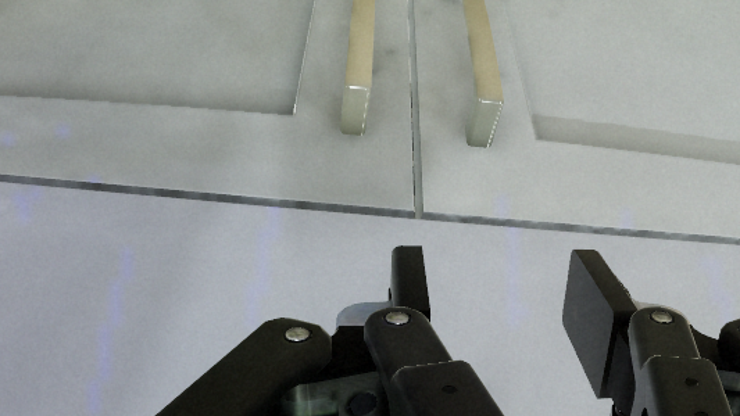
how much to nudge the hand left or right for the spot at pixel (736, 63)
(Unit: cm)
22.9 cm right
Find the left/right offset of the spot at pixel (136, 42) relative to the tips of the gripper. (Unit: cm)
16.9 cm left
What's the approach distance from the fingertips to the spot at pixel (136, 42) (cm)?
22.3 cm
In the tool frame, what's the up-or-down component of the offset to the spot at pixel (736, 63) from the tool axis (cm)?
2.9 cm up
Would the spot at pixel (736, 63) remain out ahead of the end effector after it moves 40 cm forward?
No
Up or down from the gripper's aim in the wrist cam: how far to the spot at pixel (136, 42) (cm)?
4.5 cm up
